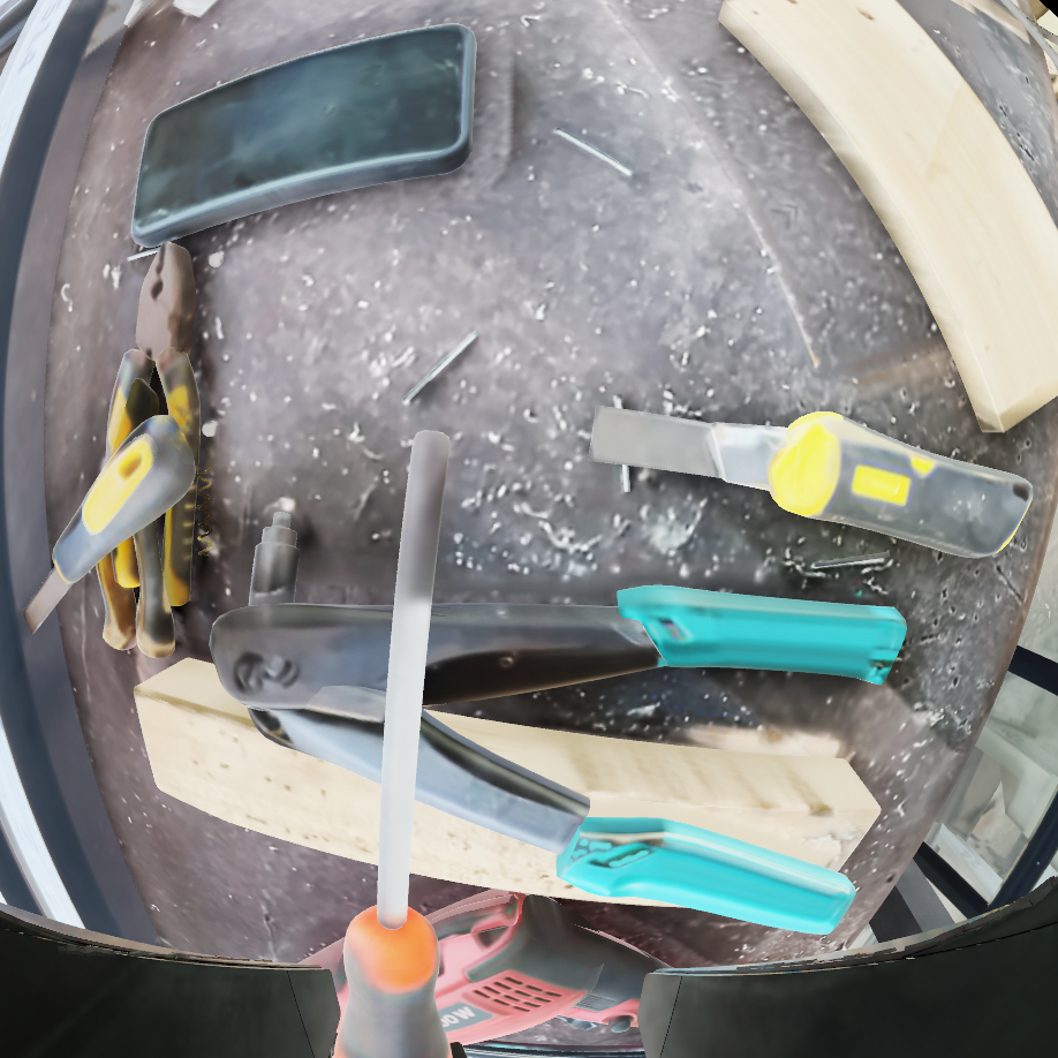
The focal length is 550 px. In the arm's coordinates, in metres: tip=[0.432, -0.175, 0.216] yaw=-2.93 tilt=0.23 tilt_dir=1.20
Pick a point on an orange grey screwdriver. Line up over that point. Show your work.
Orange grey screwdriver: at (398, 972)
Spot straight below the gripper: (542, 670)
Offset right in the image ≈ -0.018 m
Offset up in the image ≈ -0.016 m
Image right, in the arm's axes = (cos(yaw), sin(yaw)) = (cos(-2.93), sin(-2.93)) = (-0.978, -0.210)
Image up, in the arm's axes = (-sin(yaw), cos(yaw)) = (0.210, -0.978)
Move = offset right × image right + offset up × image up = -0.018 × (-0.978, -0.210) + (-0.016) × (0.210, -0.978) = (0.014, 0.019) m
New position = tip + move = (0.432, -0.175) + (0.014, 0.019) = (0.446, -0.156) m
Length of the move = √(0.014² + 0.019²) = 0.024 m
Lined up to begin with (within 0.02 m)? 0.024 ≥ 0.02, so no
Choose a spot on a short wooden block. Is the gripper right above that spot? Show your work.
Short wooden block: at (989, 246)
Spot straight below the gripper: (542, 670)
Offset right in the image ≈ 0.191 m
Offset up in the image ≈ 0.180 m
Image right, in the arm's axes = (cos(yaw), sin(yaw)) = (cos(-2.93), sin(-2.93)) = (-0.978, -0.210)
Image up, in the arm's axes = (-sin(yaw), cos(yaw)) = (0.210, -0.978)
Move = offset right × image right + offset up × image up = 0.191 × (-0.978, -0.210) + 0.180 × (0.210, -0.978) = (-0.149, -0.216) m
New position = tip + move = (0.432, -0.175) + (-0.149, -0.216) = (0.283, -0.391) m
Length of the move = √((-0.149)² + (-0.216)²) = 0.262 m
Lined up (within 0.02 m)? 0.262 ≥ 0.02, so no
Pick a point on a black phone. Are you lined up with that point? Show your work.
Black phone: at (422, 73)
Spot straight below the gripper: (542, 670)
Offset right in the image ≈ -0.048 m
Offset up in the image ≈ 0.242 m
Image right, in the arm's axes = (cos(yaw), sin(yaw)) = (cos(-2.93), sin(-2.93)) = (-0.978, -0.210)
Image up, in the arm's axes = (-sin(yaw), cos(yaw)) = (0.210, -0.978)
Move = offset right × image right + offset up × image up = -0.048 × (-0.978, -0.210) + 0.242 × (0.210, -0.978) = (0.098, -0.227) m
New position = tip + move = (0.432, -0.175) + (0.098, -0.227) = (0.530, -0.402) m
Length of the move = √(0.098² + (-0.227)²) = 0.247 m
Lined up (within 0.02 m)? 0.247 ≥ 0.02, so no
